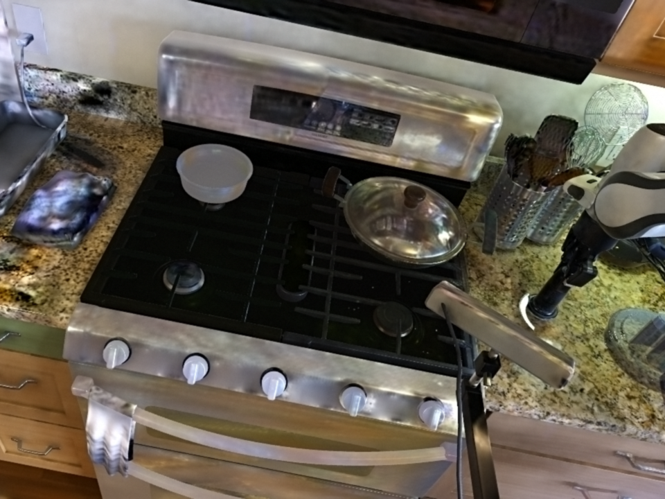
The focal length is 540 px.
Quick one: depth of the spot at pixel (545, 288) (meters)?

About 1.128 m

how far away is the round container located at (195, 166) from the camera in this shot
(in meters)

About 1.256 m

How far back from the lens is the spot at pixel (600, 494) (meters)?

About 1.284 m

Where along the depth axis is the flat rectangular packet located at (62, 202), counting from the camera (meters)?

About 1.105 m

